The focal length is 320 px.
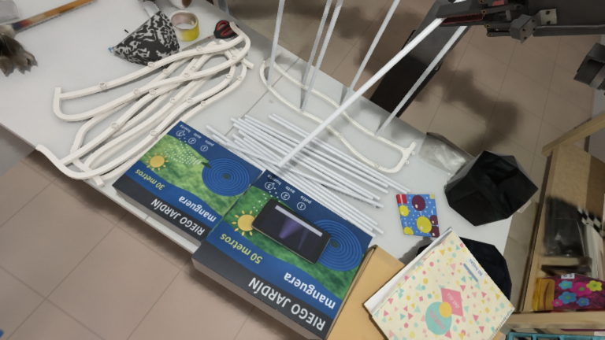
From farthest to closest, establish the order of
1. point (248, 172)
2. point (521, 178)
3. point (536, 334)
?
point (536, 334)
point (521, 178)
point (248, 172)

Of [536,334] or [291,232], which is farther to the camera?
[536,334]

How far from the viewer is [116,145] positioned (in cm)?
84.2

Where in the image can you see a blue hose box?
(280, 272)

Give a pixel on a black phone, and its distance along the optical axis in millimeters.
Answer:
(277, 223), 719 millimeters

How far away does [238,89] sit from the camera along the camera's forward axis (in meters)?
1.014

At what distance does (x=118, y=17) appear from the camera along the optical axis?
103.6cm

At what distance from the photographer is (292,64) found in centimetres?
110.7

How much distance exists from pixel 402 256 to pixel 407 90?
702 millimetres

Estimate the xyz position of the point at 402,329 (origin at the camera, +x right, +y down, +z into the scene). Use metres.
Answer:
(0.206, 0.328, 0.649)

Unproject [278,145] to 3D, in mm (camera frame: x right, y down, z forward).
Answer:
(-72, -72, 944)

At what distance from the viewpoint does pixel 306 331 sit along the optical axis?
2.183 ft

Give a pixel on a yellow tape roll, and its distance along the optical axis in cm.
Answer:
[192, 35], 103.8 cm

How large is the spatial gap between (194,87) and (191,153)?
0.285m

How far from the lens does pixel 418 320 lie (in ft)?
2.174

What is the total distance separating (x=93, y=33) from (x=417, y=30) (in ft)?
3.470

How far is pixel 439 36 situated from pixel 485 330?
2.896ft

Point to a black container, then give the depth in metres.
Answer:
(492, 179), 0.855 metres

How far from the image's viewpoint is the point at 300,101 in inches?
41.09

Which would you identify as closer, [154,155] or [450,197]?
[154,155]

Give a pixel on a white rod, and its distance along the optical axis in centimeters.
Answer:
(414, 43), 55.3 centimeters

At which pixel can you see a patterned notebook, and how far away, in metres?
[430,301], 0.683 metres

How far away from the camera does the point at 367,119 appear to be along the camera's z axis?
1.071 metres
